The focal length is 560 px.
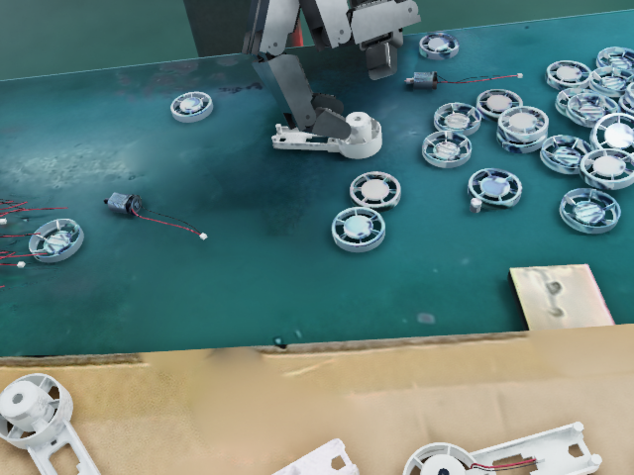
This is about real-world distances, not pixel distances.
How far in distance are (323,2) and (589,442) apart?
0.286 metres

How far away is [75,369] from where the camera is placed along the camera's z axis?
13.38 inches

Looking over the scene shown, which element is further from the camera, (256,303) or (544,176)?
(544,176)

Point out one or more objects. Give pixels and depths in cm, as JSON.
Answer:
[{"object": "white housing", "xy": [20, 398], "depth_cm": 31.8}, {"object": "round spoked disc", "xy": [496, 185], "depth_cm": 42.4}]

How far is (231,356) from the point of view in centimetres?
33.8

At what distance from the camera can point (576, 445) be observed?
278 millimetres

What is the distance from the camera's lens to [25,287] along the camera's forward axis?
41.0 centimetres

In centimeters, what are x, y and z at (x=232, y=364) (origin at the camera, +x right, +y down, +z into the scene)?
(-5.1, 7.6, 33.5)

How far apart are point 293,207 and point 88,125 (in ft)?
0.779

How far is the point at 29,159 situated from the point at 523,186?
0.428 meters

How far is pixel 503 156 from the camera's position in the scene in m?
0.455

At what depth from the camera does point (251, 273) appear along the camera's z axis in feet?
1.310

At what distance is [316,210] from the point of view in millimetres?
435

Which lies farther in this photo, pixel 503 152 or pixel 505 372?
pixel 503 152

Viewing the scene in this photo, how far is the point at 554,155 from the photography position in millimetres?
443

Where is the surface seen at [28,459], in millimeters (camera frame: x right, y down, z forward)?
(-159, 123, 309)

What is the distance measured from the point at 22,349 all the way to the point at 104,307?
0.058 meters

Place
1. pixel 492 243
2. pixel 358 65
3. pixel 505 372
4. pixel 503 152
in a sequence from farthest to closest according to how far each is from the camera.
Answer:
pixel 358 65 > pixel 503 152 > pixel 492 243 > pixel 505 372
